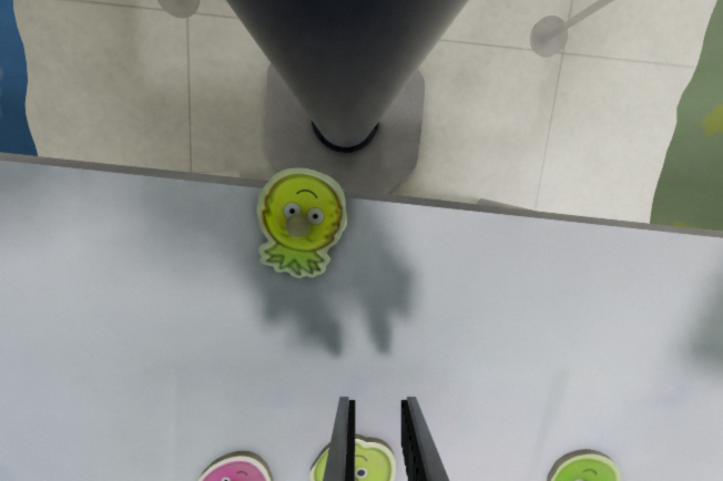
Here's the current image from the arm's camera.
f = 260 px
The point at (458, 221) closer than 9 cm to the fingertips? No.
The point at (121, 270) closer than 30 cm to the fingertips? Yes.
